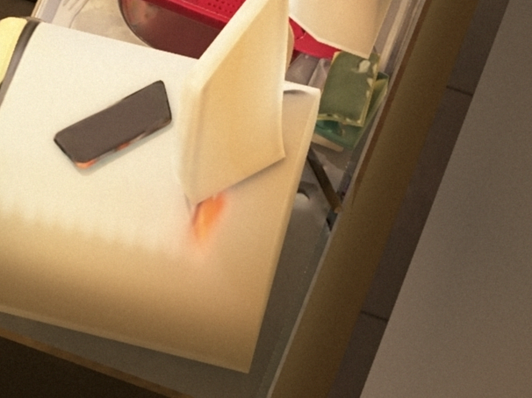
The mobile phone is approximately 6 cm in width.
In the real world, the longest dimension of the mobile phone is about 15 cm.
